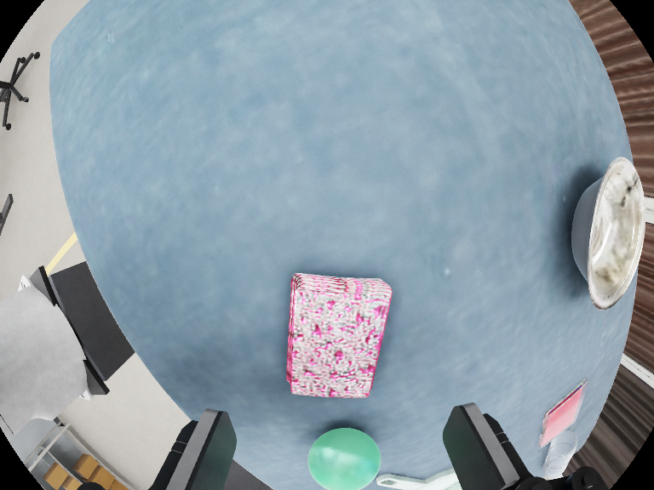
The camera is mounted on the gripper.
(1) The green ball at (352, 458) or the red flat box at (553, 428): which one is farther away from the camera?
Solution: red flat box
(2) Find the difference in distance from the camera, point (553, 67) versus point (228, 429). (Unit: cm) Roughly is fine.
Solution: 6
(3) For this image, determine the depth of point (189, 335). (Unit: cm) Roughly is fine.
Solution: 18
(4) Checking: how far is the bowl at (610, 203) from my camera right now? (Unit: cm) Roughly is fine.
Solution: 15
(5) in the picture how much farther away point (607, 247) is than point (170, 30)
(Unit: cm) Roughly is fine.
Solution: 3
